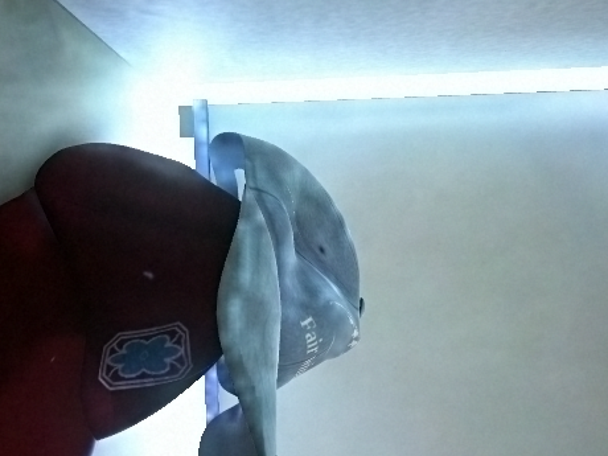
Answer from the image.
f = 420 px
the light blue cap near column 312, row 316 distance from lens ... 22.1 cm
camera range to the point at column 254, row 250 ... 16.5 cm
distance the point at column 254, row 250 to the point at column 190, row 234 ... 9.3 cm
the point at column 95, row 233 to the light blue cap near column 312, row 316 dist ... 12.6 cm
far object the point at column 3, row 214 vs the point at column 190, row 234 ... the point at column 190, row 234
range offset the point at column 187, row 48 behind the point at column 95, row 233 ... 13.1 cm
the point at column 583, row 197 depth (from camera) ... 51.4 cm
